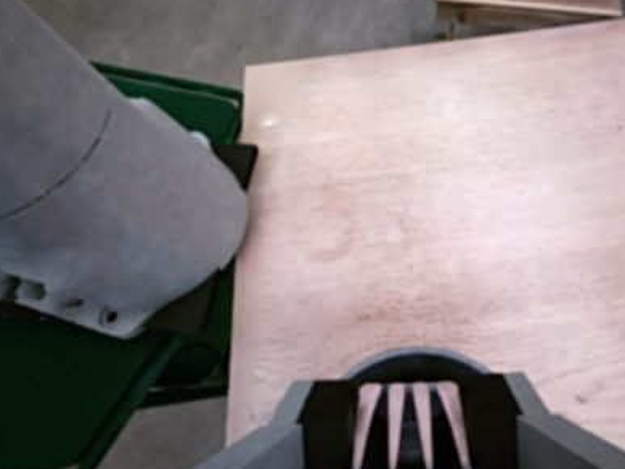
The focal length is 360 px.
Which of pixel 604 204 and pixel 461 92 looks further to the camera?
pixel 461 92

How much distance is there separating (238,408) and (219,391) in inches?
18.36

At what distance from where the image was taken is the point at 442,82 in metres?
0.346

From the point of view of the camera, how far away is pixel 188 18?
164.8 cm

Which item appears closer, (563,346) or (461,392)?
(461,392)

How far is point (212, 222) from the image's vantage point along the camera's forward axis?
30.8cm

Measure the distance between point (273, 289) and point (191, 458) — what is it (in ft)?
2.933

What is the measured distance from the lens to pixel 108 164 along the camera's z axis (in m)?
0.226

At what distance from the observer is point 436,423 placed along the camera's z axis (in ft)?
0.822

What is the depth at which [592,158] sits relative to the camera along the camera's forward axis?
0.275 m

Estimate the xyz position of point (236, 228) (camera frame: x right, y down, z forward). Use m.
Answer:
(-0.053, -0.009, 0.330)

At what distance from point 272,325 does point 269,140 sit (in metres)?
0.181

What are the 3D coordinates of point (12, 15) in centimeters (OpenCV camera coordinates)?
(-11.8, -9.5, 17.8)

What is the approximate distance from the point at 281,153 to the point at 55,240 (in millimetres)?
189

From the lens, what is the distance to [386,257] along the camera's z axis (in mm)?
304

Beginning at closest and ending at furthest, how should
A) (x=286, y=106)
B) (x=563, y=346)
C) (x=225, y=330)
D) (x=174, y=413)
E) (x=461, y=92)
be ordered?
(x=563, y=346) < (x=461, y=92) < (x=286, y=106) < (x=225, y=330) < (x=174, y=413)

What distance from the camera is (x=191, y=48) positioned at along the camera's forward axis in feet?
5.160
